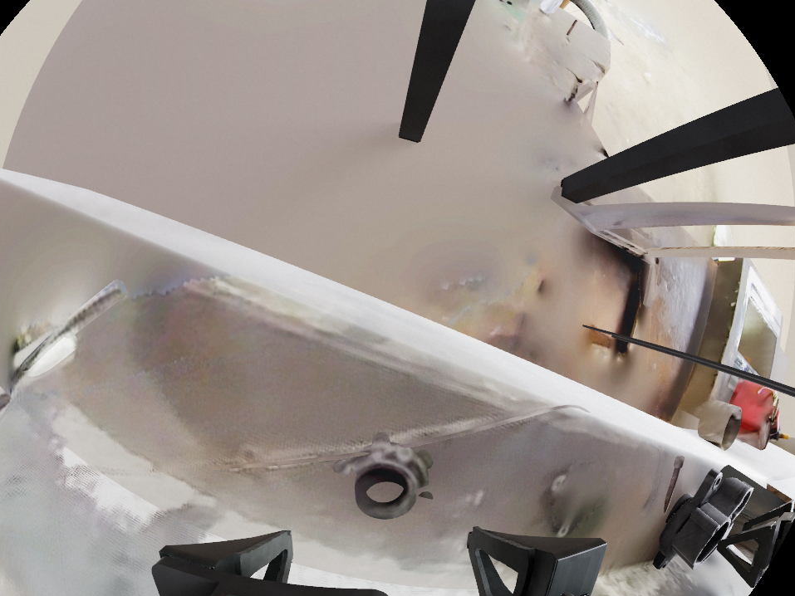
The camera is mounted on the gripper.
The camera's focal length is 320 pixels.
**In the direction the fingers point, how far is pixel (387, 451) ahead of the jaws?**
Roughly 9.2 cm

**Where does pixel (387, 451) lie vertically with respect to the gripper's line of approach, according to the wrist camera?**
Up: 2.4 cm

**how much distance between gripper fingers and pixel (379, 446)**
Roughly 9.5 cm

